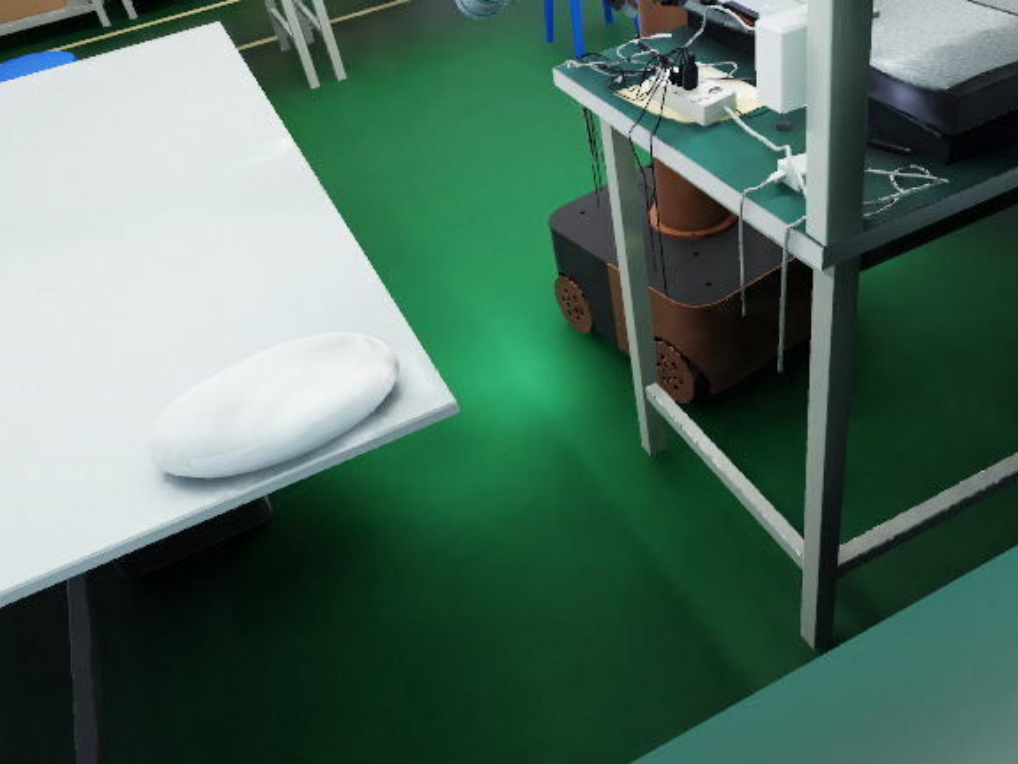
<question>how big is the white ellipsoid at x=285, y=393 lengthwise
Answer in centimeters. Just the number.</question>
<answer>22.0</answer>
